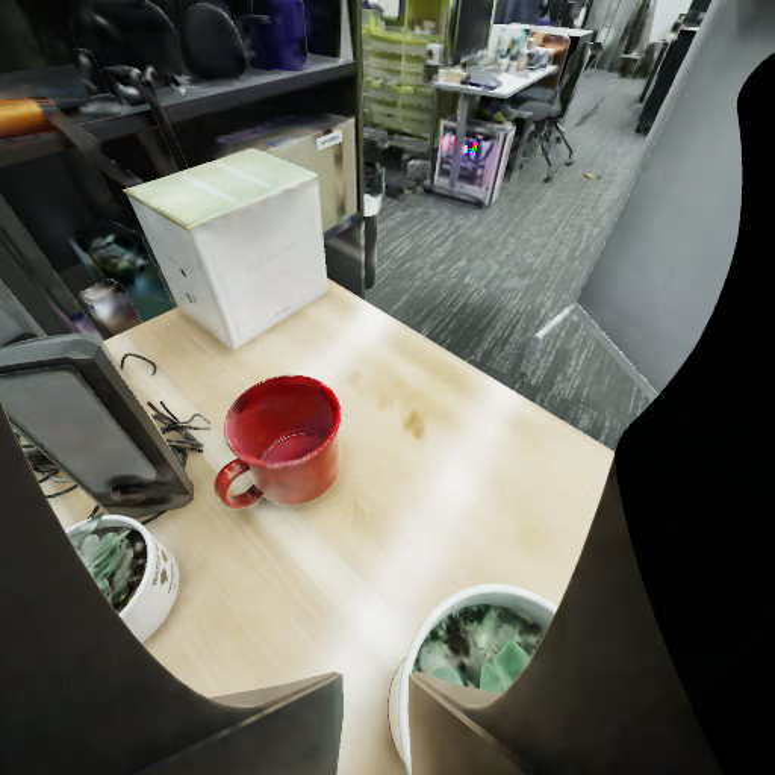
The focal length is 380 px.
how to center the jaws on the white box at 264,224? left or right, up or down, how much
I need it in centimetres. That's 12.7 centimeters left and 20.0 centimeters up.
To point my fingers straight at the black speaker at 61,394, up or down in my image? Should be up.
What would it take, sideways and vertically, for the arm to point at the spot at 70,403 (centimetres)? Move the gripper 18.4 centimeters left and 4.5 centimeters up.
